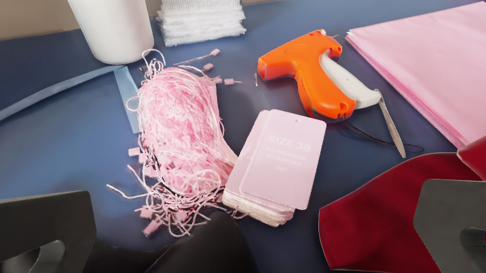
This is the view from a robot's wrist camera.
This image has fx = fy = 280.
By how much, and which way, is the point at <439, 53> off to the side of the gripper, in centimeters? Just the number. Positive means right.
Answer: +23.3
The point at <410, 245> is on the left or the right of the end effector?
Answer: right
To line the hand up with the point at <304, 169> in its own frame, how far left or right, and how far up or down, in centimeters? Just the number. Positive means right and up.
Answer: [+5.0, -3.7]
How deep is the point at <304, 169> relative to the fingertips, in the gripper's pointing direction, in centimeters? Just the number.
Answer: 12.2
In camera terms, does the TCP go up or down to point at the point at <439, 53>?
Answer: up
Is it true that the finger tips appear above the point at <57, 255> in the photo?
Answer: yes
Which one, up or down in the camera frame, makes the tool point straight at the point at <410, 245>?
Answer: down
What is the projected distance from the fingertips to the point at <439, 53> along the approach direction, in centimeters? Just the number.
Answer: 26.9
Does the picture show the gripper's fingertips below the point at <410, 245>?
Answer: no
